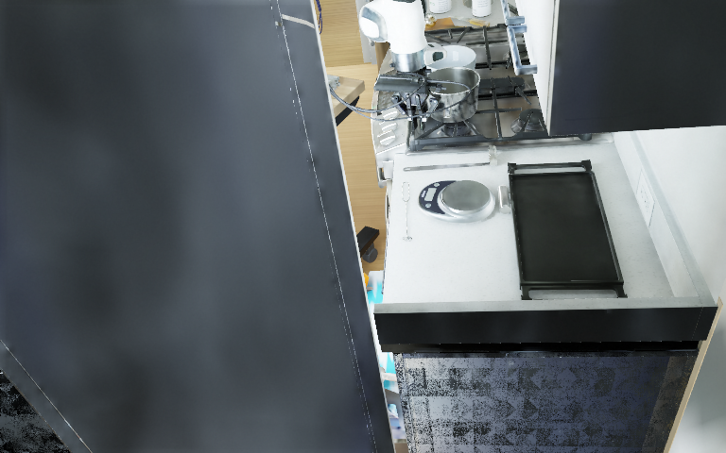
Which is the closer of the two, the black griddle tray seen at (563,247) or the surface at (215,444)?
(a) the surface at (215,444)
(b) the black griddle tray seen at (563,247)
b
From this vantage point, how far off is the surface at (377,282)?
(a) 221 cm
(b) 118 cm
a
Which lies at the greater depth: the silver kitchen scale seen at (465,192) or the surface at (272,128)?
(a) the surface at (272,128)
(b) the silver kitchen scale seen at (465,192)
b
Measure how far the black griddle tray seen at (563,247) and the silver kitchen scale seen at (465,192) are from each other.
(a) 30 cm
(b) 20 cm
a
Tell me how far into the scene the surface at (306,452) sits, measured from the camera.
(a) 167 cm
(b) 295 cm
a
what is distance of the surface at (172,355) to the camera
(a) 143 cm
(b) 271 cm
a
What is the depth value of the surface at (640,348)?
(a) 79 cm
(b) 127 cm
b
